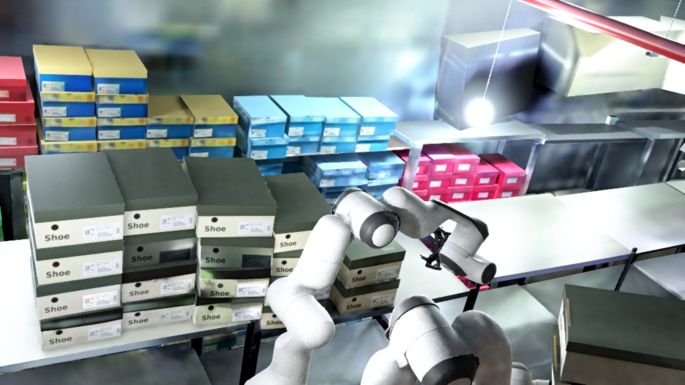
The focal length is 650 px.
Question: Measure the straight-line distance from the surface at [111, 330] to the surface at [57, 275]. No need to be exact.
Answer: 1 ft

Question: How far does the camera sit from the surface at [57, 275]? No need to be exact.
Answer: 6 ft

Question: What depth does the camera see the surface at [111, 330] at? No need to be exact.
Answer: 7 ft

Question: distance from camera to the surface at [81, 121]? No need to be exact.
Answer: 10 ft

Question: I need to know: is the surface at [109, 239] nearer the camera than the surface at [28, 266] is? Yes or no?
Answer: Yes

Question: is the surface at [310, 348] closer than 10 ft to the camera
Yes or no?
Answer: Yes

